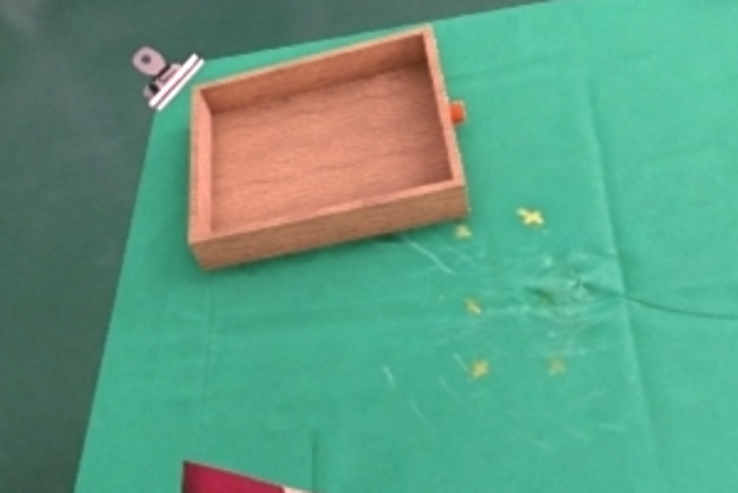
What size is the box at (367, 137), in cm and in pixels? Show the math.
Real size ≈ 24.8 cm
Endpoints: (190, 174), (464, 117)
Apparent size = √((464 - 190)² + (174 - 117)²) = 280 px
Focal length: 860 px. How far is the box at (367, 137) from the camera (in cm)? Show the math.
Distance = focal length · real size / apparent size = 860 · 24.8 / 280 = 76.2 cm
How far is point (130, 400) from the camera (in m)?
0.720
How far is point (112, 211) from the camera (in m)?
1.873
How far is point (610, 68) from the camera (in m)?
0.761
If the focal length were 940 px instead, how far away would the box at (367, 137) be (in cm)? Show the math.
Distance = focal length · real size / apparent size = 940 · 24.8 / 280 = 83.3 cm
